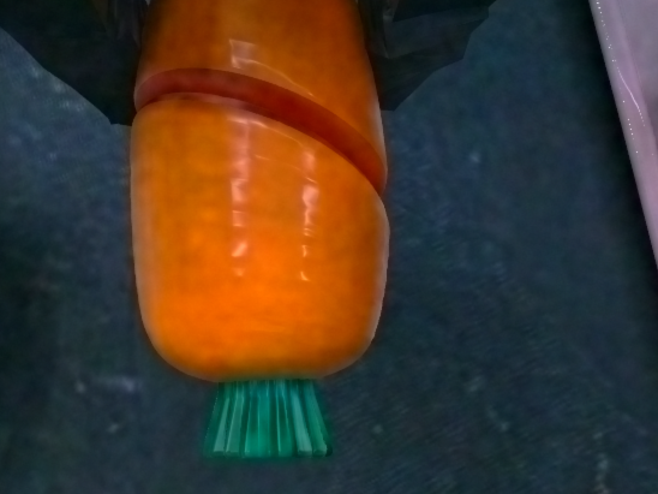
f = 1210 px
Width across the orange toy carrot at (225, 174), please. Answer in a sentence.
The physical width of the orange toy carrot at (225, 174) comes out to 3.3 cm.
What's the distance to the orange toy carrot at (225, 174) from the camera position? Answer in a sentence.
From where the picture was taken, the orange toy carrot at (225, 174) is about 15.0 cm away.
